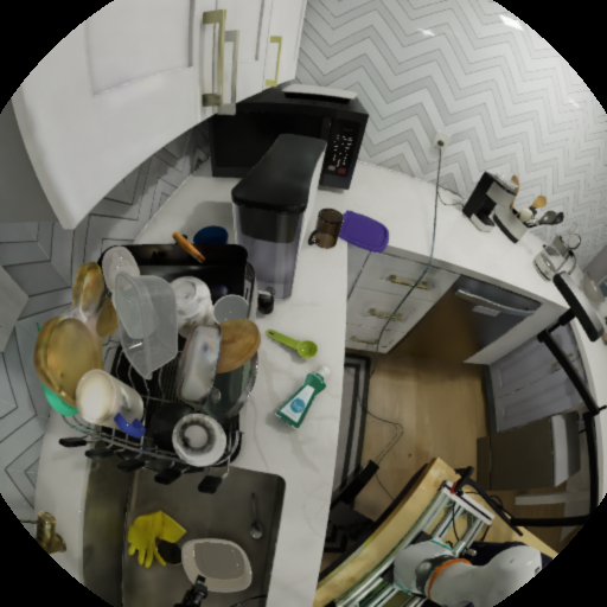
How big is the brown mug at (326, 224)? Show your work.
Physical size ≈ 11.4 cm
Edges: (320, 247), (332, 208)
Size in pixels = √((332 - 320)² + (247 - 208)²) = 41 px
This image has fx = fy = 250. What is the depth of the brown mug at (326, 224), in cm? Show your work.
Distance from the camera = focal length × physical size / size in pixels = 250 × 11.4 / 41 = 69.5 cm
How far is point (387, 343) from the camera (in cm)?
131.6
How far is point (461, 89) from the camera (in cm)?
63.5
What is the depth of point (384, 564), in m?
0.34
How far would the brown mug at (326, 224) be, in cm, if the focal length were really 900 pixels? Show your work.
Distance from the camera = focal length × physical size / size in pixels = 900 × 11.4 / 41 = 250.2 cm
